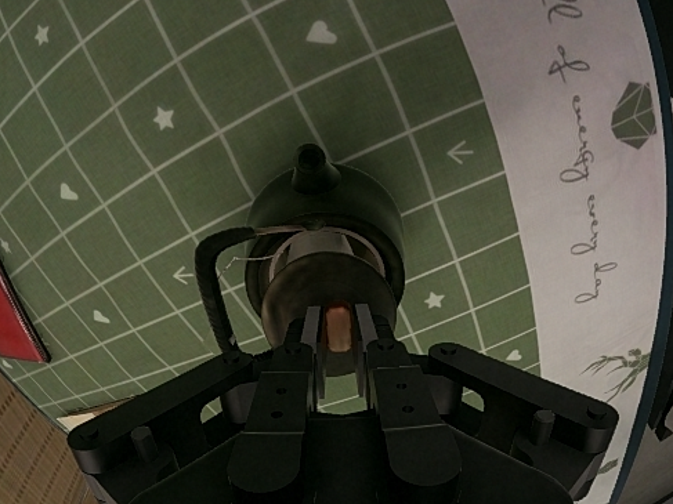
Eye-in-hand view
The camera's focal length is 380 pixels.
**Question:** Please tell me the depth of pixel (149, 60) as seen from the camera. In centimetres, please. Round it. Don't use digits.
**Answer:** Eighteen centimetres

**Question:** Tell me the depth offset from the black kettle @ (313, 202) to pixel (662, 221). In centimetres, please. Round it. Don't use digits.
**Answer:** Six centimetres

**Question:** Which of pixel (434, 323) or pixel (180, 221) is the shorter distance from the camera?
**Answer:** Pixel (180, 221)

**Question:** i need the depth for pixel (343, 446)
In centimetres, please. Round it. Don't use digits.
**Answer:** Seven centimetres

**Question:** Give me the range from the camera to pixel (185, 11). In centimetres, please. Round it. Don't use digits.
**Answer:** Seventeen centimetres

